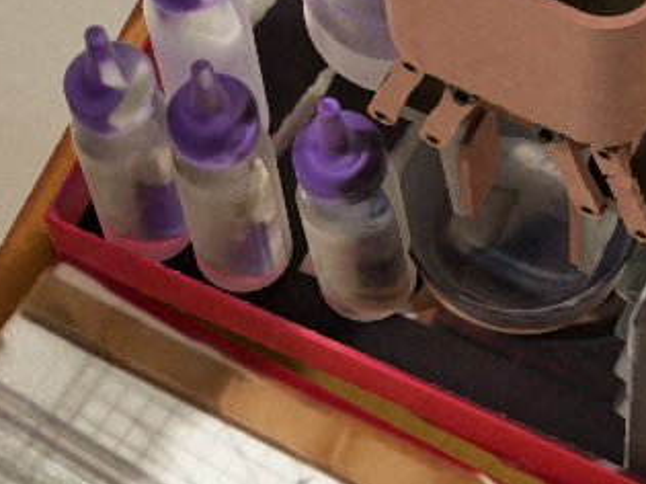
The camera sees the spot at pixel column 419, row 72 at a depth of 1.0 m.
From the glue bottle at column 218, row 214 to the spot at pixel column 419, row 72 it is 0.2 m.
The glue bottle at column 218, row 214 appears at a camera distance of 1.2 m.
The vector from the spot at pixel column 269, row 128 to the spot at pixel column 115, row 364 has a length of 0.1 m.
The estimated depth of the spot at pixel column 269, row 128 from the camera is 1.3 m.
